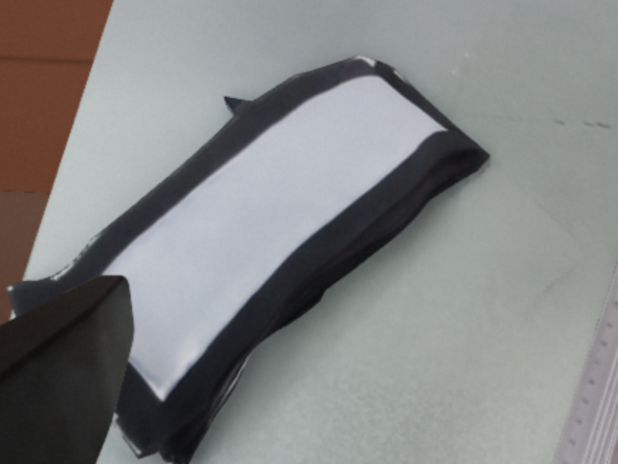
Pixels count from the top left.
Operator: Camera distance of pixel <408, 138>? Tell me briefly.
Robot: 0.390 meters from the camera.
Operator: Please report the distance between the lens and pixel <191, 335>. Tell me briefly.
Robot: 0.345 meters from the camera.
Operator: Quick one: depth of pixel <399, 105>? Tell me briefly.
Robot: Maybe 0.414 meters.
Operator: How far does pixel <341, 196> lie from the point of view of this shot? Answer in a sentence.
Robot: The camera is 0.364 meters from pixel <341, 196>.
